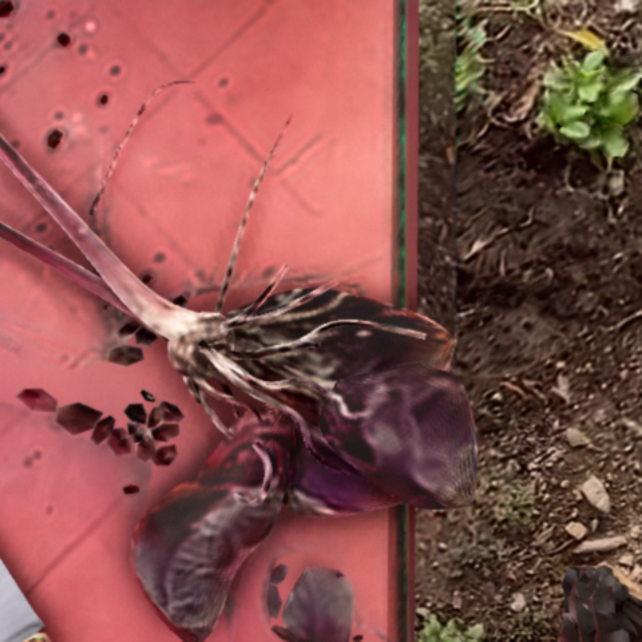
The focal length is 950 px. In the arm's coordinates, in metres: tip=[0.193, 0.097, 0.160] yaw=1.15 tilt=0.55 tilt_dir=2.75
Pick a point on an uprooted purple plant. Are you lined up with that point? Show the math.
Uprooted purple plant: pixel (325, 367)
Where the gripper would land: (201, 472)
Gap right in the picture: about 0.044 m
Gap up in the picture: about 0.035 m
Picture right, in the arm's axes = (cos(yaw), sin(yaw)) = (cos(1.15), sin(1.15)) = (0.408, 0.913)
Picture up, in the arm's axes = (-sin(yaw), cos(yaw)) = (-0.913, 0.408)
Move = gap right * picture right + gap up * picture up = 0.044 * (0.408, 0.913) + 0.035 * (-0.913, 0.408) = (-0.014, 0.054) m
Goal = tip + move = (0.193, 0.097) + (-0.014, 0.054) = (0.179, 0.151) m
Distance to move = sqrt((-0.014)^2 + 0.054^2) = 0.056 m
Lined up (within 0.02 m)? 0.056 >= 0.02, so no
